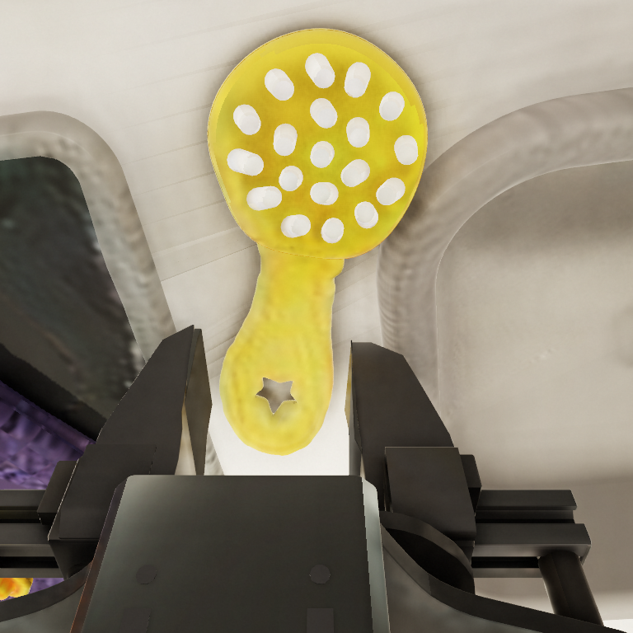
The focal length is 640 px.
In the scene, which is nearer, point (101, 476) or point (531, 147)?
point (101, 476)

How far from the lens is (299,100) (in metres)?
0.113

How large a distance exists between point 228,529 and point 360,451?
0.046 metres

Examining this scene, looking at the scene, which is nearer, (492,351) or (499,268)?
(499,268)

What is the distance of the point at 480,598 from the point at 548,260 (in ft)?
0.483

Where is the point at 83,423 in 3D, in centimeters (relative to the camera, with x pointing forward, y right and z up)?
(16.8, -6.1, -2.8)

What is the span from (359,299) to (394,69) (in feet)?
0.176

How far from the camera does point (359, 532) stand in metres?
0.062

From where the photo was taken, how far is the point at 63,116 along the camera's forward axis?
124 mm

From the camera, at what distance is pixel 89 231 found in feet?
0.442

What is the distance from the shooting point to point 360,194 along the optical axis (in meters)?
0.118

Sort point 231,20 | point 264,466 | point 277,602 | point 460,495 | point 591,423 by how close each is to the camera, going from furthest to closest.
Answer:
1. point 591,423
2. point 264,466
3. point 231,20
4. point 460,495
5. point 277,602

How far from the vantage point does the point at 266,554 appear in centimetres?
6.0

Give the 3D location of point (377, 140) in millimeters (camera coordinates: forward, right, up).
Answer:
(116, 11, 32)

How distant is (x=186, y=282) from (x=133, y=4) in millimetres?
58

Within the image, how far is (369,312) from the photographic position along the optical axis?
15.2 cm

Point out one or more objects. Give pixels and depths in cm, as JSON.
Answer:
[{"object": "yellow utensil", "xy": [307, 111], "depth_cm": 11.3}]

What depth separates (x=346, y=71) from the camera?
0.112 meters
